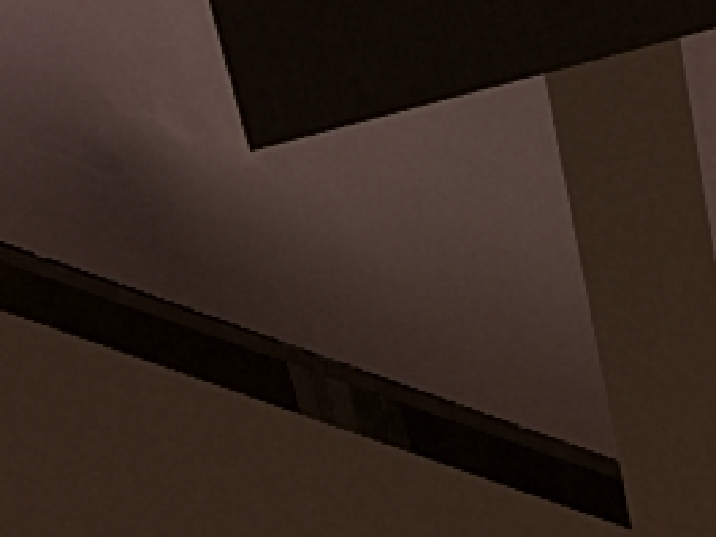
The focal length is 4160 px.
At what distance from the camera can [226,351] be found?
2574 millimetres

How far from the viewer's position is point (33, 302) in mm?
2630

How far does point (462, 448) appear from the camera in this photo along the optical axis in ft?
8.162

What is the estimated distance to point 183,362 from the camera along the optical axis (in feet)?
8.445

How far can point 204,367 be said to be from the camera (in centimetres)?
256.8

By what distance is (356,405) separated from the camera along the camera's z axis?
67.70 inches

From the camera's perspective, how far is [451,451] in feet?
8.162

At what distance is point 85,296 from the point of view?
2.626 meters

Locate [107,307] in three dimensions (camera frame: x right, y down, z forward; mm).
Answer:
(-157, 25, 2616)

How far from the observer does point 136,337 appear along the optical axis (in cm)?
259.5
